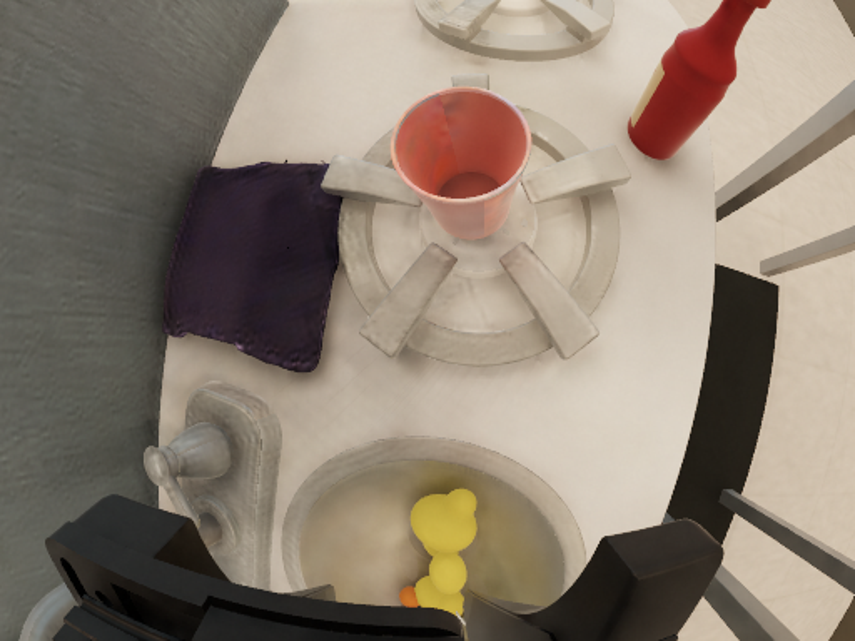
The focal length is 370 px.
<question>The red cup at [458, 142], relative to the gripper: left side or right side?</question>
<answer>I'm going with right.</answer>
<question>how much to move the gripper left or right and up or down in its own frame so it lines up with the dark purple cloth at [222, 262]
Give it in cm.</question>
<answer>The gripper should go 10 cm left and 14 cm up.</answer>
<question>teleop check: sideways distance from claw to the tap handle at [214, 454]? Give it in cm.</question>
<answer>I'd say 9 cm left.</answer>
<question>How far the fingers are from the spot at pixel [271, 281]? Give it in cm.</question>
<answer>16 cm from the fingertips.</answer>
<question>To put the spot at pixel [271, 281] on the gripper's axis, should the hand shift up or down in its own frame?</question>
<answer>In the gripper's frame, the vertical direction toward the spot at pixel [271, 281] is up.</answer>
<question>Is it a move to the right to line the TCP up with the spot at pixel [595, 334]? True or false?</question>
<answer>True</answer>
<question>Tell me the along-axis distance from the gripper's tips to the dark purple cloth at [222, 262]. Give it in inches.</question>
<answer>Around 3 in to go.</answer>
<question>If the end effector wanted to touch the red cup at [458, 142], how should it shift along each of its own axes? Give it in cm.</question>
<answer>Using the gripper's own axes, the move from the fingertips to the red cup at [458, 142] is 2 cm right, 18 cm up and 3 cm forward.</answer>
